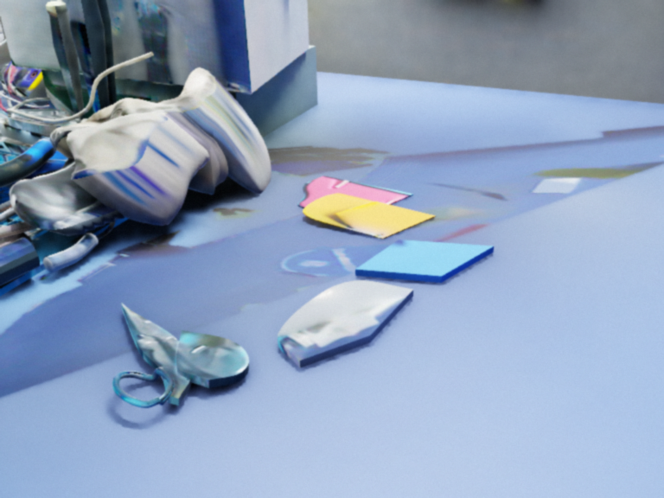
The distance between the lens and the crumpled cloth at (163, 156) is forty centimetres.
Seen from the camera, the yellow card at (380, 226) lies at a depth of forty-one centimetres.
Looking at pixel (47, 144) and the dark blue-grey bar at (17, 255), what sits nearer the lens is the dark blue-grey bar at (17, 255).
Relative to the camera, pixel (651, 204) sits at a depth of forty-three centimetres.
